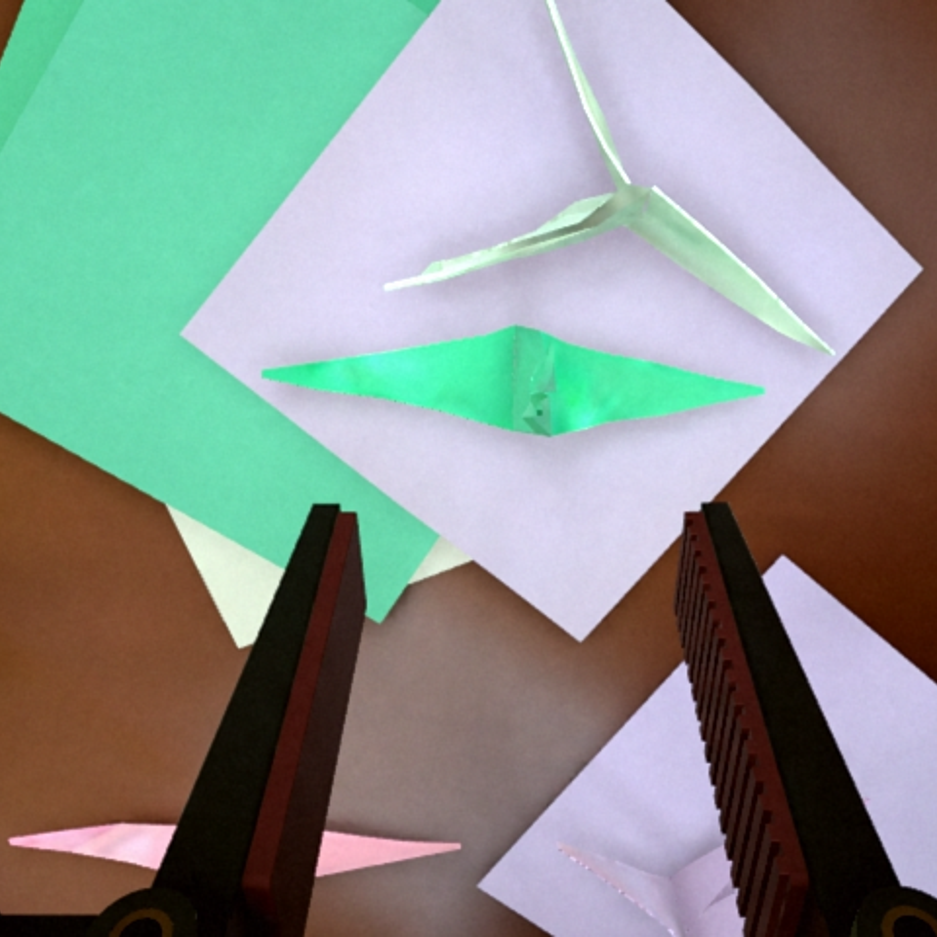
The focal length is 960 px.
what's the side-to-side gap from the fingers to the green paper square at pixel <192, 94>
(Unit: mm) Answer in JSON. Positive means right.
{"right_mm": -81}
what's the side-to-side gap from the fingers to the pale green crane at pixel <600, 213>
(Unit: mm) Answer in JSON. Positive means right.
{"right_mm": 20}
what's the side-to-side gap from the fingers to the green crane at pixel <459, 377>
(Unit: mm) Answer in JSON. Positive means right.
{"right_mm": -16}
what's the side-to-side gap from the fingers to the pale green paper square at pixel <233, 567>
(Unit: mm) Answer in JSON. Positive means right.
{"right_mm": -82}
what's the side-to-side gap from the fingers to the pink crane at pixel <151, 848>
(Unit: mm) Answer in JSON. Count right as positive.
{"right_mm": -112}
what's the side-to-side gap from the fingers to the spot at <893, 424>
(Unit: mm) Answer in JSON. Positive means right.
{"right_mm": 112}
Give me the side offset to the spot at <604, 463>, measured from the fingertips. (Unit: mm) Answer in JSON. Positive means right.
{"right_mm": 25}
